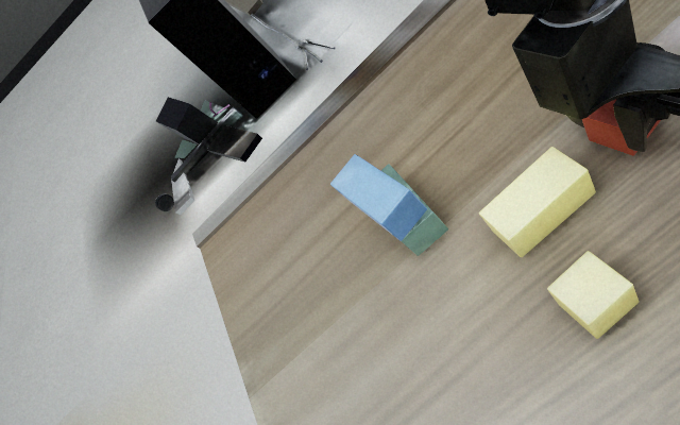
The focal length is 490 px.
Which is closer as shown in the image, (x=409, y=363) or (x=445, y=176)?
(x=409, y=363)

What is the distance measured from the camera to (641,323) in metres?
0.253

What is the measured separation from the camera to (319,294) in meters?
0.382

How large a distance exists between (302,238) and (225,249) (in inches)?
3.73

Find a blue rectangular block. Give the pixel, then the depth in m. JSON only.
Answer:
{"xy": [394, 200], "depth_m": 0.309}

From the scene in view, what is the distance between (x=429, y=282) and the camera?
33.3cm

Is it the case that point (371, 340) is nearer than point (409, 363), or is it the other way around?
point (409, 363)

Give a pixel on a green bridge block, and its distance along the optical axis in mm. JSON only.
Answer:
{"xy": [423, 238], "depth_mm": 336}

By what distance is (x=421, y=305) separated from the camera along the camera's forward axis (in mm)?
328

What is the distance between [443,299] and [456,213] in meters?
0.063

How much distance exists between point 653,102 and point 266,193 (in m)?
0.328

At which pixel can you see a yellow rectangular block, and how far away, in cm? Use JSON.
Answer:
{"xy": [528, 214], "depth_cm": 28.4}

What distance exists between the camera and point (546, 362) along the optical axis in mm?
270

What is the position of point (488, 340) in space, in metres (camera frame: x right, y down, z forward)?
(0.089, 0.077, 0.293)

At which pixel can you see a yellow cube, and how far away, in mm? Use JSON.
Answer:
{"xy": [593, 283], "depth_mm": 248}

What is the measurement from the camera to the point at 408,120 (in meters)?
0.413

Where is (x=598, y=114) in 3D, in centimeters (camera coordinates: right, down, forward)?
(15.2, -5.8, 28.6)

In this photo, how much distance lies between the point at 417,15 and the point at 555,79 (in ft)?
0.876

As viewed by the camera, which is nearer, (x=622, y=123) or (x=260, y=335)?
(x=622, y=123)

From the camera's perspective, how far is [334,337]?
356 mm

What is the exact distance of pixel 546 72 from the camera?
0.746 ft
